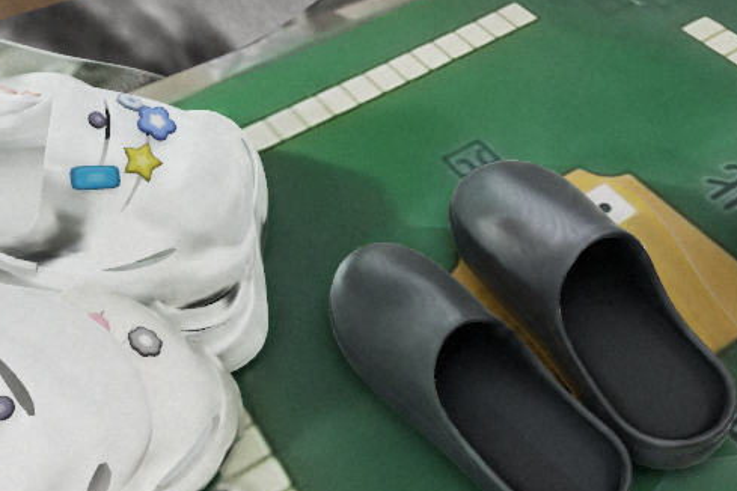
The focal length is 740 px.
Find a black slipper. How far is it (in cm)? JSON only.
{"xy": [567, 303], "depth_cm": 59.6}
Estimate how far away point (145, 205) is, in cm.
51.8
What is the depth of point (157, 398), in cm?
51.5
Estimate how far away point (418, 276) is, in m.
0.564
